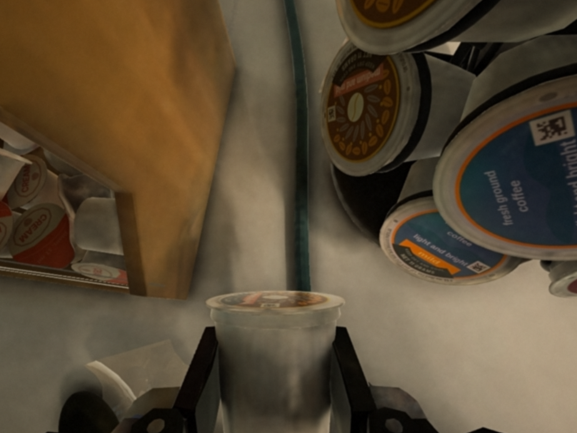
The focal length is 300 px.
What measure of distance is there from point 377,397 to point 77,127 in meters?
0.115

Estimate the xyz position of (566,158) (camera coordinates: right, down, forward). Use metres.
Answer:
(0.057, -0.012, 0.063)

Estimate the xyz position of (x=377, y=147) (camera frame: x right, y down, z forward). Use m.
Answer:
(0.030, -0.023, 0.102)

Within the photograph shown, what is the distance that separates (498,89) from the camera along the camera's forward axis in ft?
0.240

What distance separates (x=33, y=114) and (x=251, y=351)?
0.283ft

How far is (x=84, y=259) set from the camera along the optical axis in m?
0.149

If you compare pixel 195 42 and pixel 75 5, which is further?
pixel 195 42

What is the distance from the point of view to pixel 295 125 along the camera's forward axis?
0.666 feet

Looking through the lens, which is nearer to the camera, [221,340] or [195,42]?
[221,340]

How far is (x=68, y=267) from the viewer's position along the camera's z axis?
176 millimetres

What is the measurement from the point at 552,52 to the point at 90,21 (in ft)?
0.408

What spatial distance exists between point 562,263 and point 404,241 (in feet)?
0.163

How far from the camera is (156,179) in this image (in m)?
0.130

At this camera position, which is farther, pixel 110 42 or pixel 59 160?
pixel 59 160

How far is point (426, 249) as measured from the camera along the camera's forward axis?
12.6 cm

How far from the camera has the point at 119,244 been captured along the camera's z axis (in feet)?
0.434

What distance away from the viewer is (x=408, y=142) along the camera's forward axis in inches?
3.86
